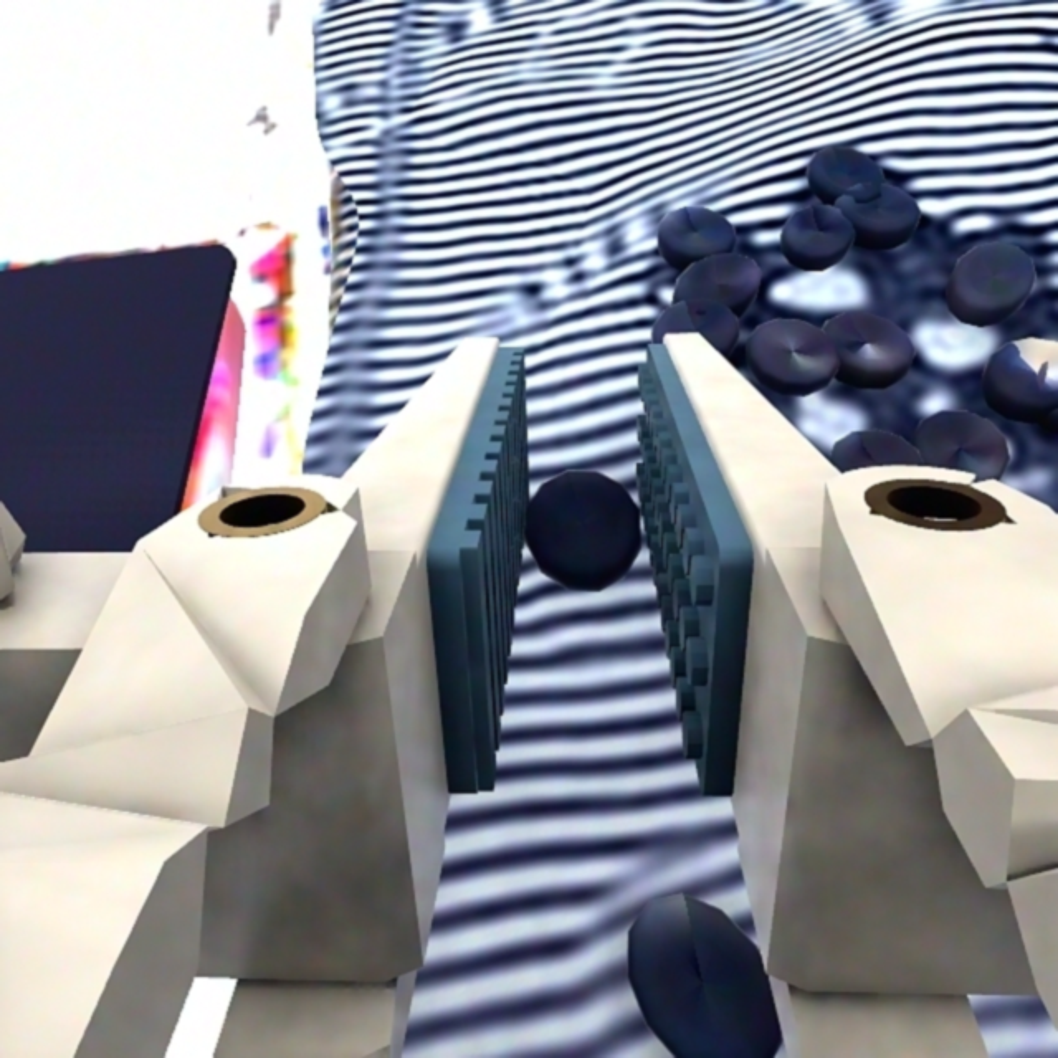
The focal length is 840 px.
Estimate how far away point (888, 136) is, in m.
0.157
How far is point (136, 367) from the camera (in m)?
0.151
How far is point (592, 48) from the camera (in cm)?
19.5
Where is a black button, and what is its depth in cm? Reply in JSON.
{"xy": [579, 531], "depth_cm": 10.3}
